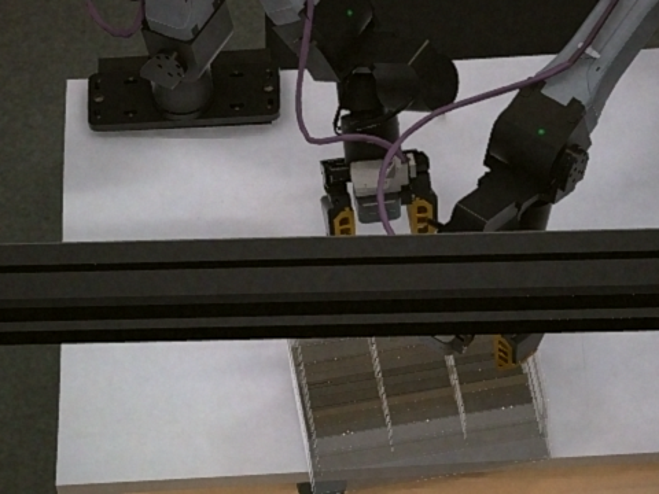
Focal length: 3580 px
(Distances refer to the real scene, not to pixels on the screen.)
| the spot at pixel (288,380) ↔ the spot at pixel (633,384) distance | 34 cm |
| camera depth of the spot at pixel (85,103) | 372 cm |
| dist the spot at pixel (261,308) to the spot at pixel (544,139) | 143 cm |
| camera-to-spot at pixel (544,139) distance | 320 cm |
| the spot at pixel (261,308) depth estimate | 179 cm |
